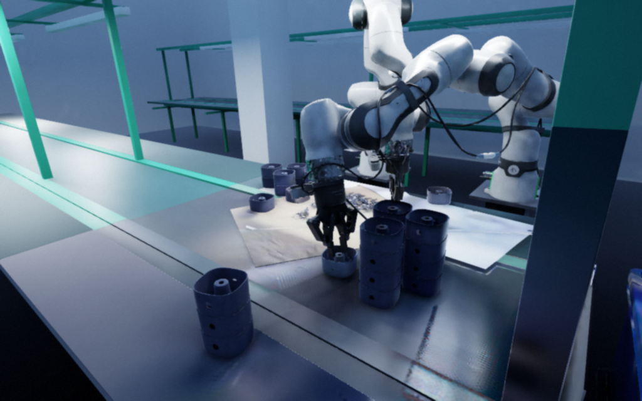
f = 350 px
<question>The white sheet at (x=479, y=246) closer than 2 m to the lens? Return a boolean.</question>
<answer>True</answer>
<question>Which has the lower depth value, pixel (x=338, y=368) or pixel (x=159, y=198)?</question>
<answer>Pixel (x=338, y=368)</answer>
<question>need distance pixel (x=159, y=198) to the white sheet at (x=479, y=246)</question>
<answer>About 1.176 m</answer>
<question>For this image, determine the depth of pixel (x=259, y=302).</question>
<answer>About 0.747 m</answer>
<question>Looking at this photo, would you say pixel (x=53, y=376) is nearer to the camera than pixel (x=336, y=234)? Return a boolean.</question>
<answer>False</answer>
<question>Is pixel (x=386, y=7) less than 2 m from the camera? Return a boolean.</question>
<answer>True</answer>
